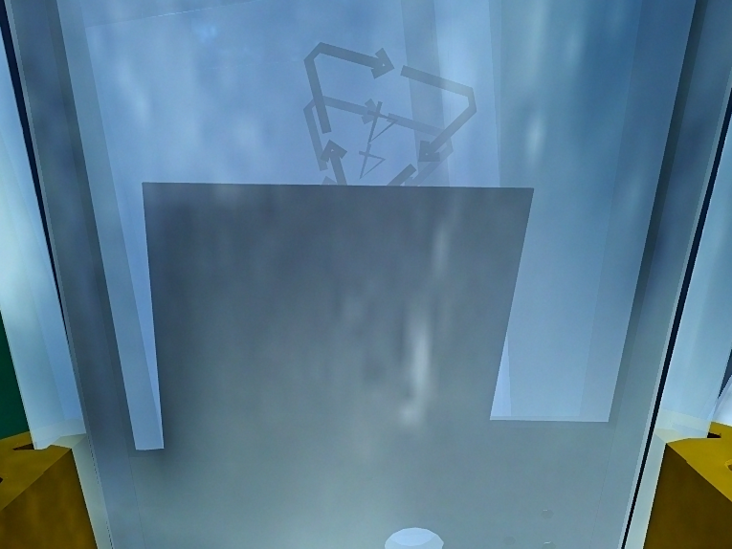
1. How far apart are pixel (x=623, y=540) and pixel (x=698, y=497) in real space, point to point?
0.7 inches
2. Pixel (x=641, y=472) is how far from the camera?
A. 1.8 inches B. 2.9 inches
B
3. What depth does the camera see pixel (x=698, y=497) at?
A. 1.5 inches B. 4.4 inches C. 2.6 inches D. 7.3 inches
C
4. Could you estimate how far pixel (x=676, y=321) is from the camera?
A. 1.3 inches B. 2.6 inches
B
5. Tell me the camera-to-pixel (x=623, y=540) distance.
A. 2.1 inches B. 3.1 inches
B
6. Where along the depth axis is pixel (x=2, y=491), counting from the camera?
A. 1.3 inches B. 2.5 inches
B
